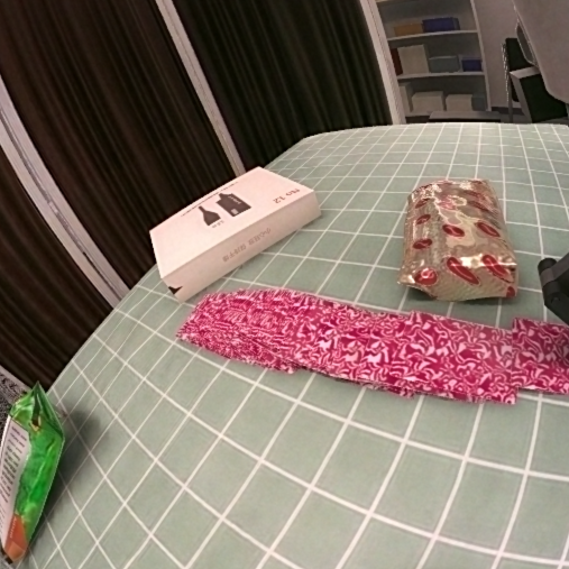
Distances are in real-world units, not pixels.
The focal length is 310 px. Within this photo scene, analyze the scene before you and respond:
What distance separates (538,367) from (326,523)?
0.160 meters

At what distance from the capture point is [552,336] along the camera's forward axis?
15.3 cm

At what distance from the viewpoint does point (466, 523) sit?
0.105 m

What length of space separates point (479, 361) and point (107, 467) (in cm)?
30.2

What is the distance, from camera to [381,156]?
46.4 cm

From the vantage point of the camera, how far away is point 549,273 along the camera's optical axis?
0.355 ft

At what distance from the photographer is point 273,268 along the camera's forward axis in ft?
1.071

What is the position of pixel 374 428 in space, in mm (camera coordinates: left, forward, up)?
(-54, 169, -88)

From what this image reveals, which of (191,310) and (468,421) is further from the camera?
(191,310)

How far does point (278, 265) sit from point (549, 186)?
0.348 metres

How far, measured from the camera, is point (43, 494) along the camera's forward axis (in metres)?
0.169

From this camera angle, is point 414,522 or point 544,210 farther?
point 544,210

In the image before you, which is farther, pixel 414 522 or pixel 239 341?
pixel 239 341

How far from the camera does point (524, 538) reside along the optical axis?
3.28 inches

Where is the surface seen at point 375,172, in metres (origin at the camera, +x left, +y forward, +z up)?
(-0.133, 0.424, 0.167)

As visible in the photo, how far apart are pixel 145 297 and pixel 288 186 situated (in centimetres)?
23.5

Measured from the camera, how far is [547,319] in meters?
0.167
